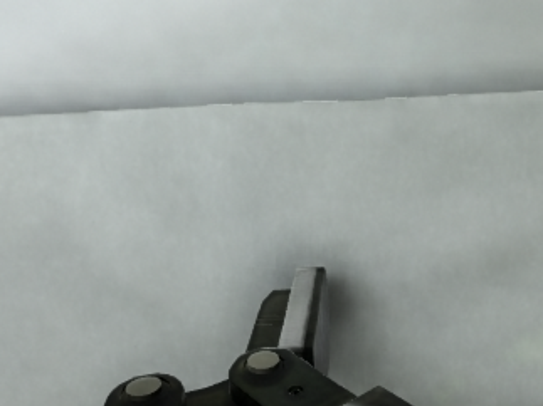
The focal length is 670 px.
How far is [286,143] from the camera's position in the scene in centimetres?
15.7

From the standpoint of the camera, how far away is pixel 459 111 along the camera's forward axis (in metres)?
0.150

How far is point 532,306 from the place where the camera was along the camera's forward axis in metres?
0.153

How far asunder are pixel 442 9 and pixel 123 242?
0.306ft

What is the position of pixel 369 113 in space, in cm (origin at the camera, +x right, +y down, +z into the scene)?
(2.3, -2.1, 15.3)

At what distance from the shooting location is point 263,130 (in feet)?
0.515

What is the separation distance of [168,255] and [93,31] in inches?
2.21

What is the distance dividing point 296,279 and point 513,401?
0.063 metres

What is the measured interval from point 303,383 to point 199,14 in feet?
0.308

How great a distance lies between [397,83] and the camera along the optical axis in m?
0.156

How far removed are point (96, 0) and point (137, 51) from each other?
15mm

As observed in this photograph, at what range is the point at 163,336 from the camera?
0.168 metres

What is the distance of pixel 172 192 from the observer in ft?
0.532

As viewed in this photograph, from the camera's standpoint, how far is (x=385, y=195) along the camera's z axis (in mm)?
155

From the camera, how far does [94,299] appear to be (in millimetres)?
168

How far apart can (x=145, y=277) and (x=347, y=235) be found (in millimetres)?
49

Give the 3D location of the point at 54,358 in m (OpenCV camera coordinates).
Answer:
(-0.051, 0.037, 0.171)

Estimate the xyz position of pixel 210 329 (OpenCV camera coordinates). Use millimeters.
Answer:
(-14, 31, 166)
